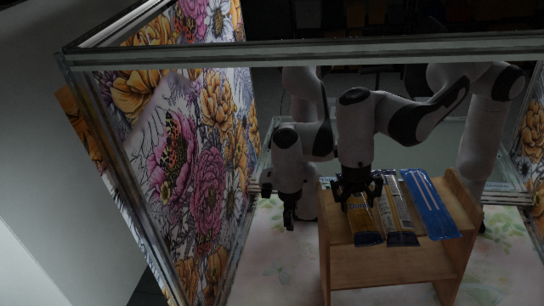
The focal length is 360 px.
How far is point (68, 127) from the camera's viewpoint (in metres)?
1.14

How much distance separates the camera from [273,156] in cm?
98.5

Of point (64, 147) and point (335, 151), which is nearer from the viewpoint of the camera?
point (335, 151)

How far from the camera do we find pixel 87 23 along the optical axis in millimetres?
1201

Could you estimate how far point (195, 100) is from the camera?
1.18 metres

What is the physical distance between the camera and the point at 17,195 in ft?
3.17

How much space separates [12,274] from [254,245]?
2.685 ft

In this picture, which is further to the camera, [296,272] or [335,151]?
[296,272]

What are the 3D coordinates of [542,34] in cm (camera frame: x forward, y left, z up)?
(46.7, -34.7, 15.2)

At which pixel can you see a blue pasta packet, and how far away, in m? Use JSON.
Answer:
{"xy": [431, 199], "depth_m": 0.978}

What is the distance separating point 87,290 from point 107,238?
0.18 m

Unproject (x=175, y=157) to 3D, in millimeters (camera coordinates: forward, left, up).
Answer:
(1045, 276, -13)

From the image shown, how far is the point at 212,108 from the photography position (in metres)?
1.32

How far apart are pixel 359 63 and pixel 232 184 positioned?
111.8cm

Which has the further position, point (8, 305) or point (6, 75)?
point (8, 305)

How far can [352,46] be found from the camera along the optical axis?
49.8cm

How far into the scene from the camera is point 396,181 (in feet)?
3.49

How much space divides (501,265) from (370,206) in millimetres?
693
